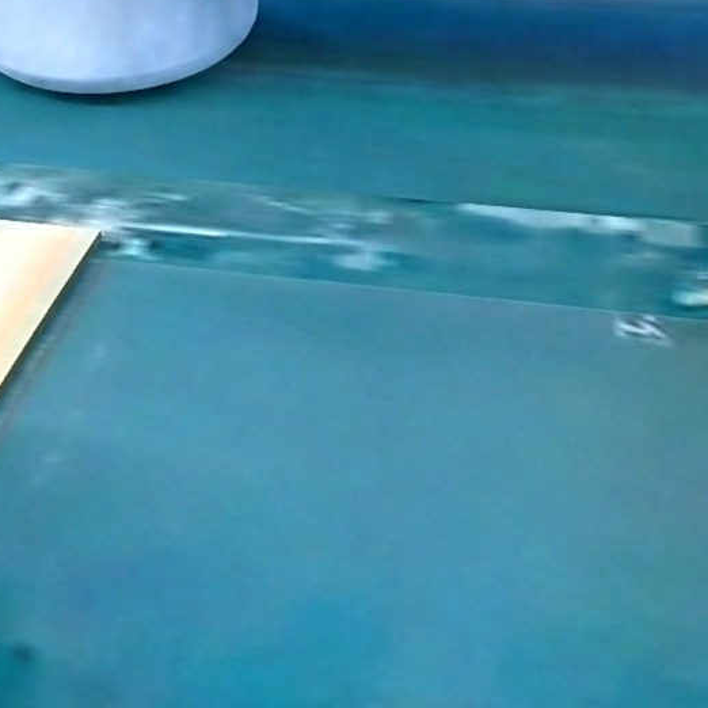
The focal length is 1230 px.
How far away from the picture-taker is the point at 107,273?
541 millimetres

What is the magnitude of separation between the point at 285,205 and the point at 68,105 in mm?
164

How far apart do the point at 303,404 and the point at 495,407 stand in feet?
0.24

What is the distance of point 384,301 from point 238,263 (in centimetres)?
7.0

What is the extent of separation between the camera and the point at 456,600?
16.10 inches

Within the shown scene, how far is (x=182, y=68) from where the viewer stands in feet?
2.15

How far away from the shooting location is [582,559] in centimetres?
42.0

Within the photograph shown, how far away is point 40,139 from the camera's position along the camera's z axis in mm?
632

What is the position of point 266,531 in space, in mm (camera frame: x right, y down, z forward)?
(-30, 60, 432)

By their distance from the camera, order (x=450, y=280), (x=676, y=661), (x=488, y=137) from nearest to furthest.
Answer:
(x=676, y=661) → (x=450, y=280) → (x=488, y=137)

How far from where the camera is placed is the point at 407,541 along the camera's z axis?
42.7 centimetres

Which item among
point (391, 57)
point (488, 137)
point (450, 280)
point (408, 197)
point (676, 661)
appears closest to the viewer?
point (676, 661)

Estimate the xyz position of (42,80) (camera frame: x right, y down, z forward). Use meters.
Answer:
(-0.168, -0.148, 0.650)

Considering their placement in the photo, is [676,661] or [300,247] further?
[300,247]

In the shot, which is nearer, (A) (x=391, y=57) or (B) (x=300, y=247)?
(B) (x=300, y=247)

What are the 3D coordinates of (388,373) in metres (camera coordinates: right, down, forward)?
(0.014, 0.007, 0.489)

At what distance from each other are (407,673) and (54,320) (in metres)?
0.22

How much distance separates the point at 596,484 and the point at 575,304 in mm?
100

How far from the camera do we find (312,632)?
40.1 cm

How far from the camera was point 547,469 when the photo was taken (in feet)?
1.48

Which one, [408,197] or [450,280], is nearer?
[450,280]

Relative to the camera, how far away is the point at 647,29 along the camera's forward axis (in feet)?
2.32

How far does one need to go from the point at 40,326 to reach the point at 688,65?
388 mm
